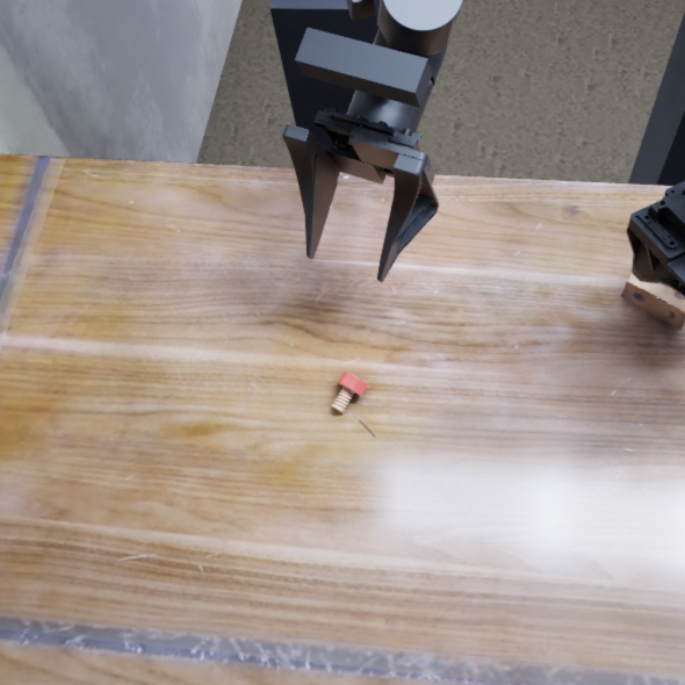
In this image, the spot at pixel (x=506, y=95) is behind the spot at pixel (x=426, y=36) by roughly 141.1 cm.
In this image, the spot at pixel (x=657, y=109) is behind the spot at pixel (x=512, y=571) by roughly 54.0 cm.
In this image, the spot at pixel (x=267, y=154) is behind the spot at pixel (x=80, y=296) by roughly 114.9 cm.
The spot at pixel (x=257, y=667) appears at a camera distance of 69.8 cm.
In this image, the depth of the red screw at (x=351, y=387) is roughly 77.1 cm.
